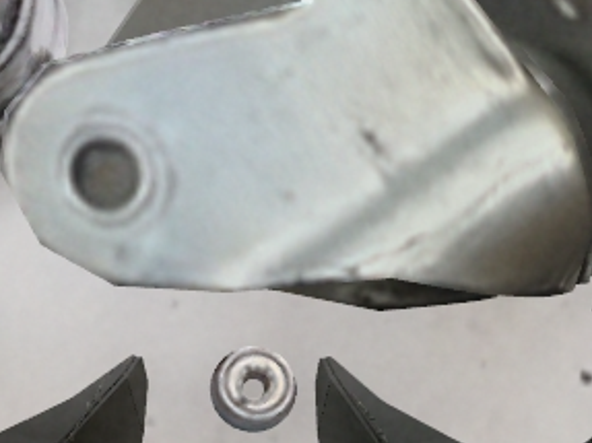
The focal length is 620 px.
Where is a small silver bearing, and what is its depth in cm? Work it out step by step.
Position in the image: (277, 376)
Edges: (210, 389), (297, 389)
Apparent span = 297 − 210 = 87 px
Physical span ≈ 2.1 cm
Distance = focal length × physical span ÷ apparent span = 620 × 2.1 ÷ 87 = 15.0 cm
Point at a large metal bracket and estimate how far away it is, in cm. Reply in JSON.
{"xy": [454, 56], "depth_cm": 8.7}
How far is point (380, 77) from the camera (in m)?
0.08
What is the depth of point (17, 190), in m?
0.07
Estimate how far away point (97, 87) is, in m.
0.07
